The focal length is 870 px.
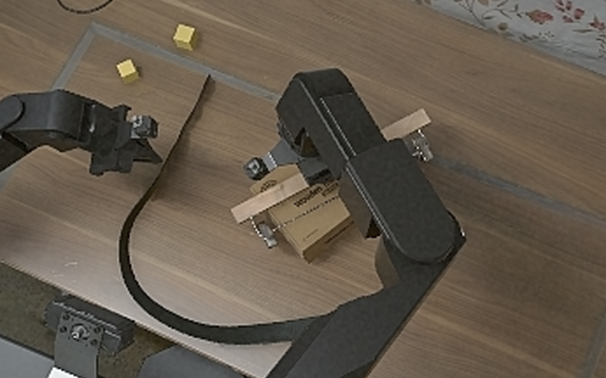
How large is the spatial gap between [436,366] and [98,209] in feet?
2.079

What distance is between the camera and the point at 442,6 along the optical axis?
5.194ft

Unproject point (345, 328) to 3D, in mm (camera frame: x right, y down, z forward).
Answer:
(50, 163, 1004)

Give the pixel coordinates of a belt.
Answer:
(130,280)

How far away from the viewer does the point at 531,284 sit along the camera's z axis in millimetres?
1393

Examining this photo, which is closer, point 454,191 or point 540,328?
point 540,328

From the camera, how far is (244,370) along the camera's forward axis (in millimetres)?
1398

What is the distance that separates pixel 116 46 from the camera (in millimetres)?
1629

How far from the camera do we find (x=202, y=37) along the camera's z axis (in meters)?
1.616

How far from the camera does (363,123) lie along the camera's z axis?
3.713 ft

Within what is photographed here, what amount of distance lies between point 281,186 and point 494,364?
0.449m

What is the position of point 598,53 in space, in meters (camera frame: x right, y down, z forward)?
(0.513, -0.235, 1.500)

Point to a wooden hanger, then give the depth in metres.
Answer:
[239,212], 1.411 metres

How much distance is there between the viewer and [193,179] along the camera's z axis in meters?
1.523

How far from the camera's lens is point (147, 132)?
4.167 feet

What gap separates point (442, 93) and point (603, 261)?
0.402 metres

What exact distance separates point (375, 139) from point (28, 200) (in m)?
0.698
